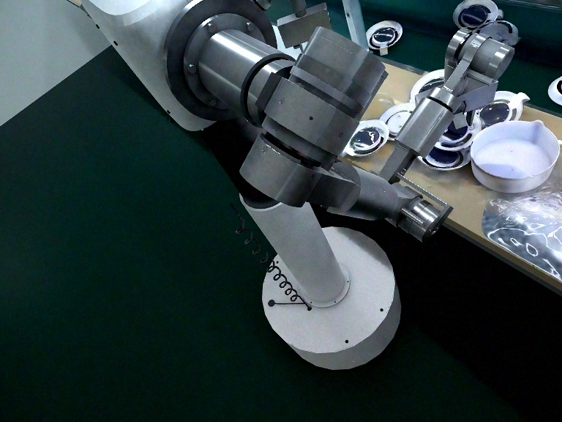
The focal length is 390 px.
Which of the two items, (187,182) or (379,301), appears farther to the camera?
(187,182)

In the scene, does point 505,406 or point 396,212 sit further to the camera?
point 505,406

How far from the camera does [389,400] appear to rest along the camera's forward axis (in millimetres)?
1432

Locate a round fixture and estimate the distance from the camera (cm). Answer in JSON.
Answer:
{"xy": [363, 140], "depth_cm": 113.1}

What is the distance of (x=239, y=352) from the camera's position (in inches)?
68.50

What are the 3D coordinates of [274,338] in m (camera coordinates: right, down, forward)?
(-0.027, 0.563, 1.719)

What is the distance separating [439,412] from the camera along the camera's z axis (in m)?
1.358

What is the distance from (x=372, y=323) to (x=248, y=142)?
824mm

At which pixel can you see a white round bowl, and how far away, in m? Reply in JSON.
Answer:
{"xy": [506, 149], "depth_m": 0.980}

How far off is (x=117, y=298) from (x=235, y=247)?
0.732 metres

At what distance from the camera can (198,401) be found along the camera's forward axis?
1675 mm

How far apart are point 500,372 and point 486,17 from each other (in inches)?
47.52

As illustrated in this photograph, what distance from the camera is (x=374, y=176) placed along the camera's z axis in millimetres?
590

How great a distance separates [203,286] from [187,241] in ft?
1.100

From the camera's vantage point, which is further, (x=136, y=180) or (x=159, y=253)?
(x=136, y=180)

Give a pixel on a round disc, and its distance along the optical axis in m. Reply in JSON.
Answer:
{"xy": [383, 35], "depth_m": 1.407}

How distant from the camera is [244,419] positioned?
5.144 feet

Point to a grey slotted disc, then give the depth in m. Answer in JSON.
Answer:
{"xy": [497, 32], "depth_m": 1.208}

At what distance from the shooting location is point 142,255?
229.6 centimetres

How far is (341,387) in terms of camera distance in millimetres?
1513

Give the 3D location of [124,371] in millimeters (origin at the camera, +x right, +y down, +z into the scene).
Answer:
(-754, 775, 1883)
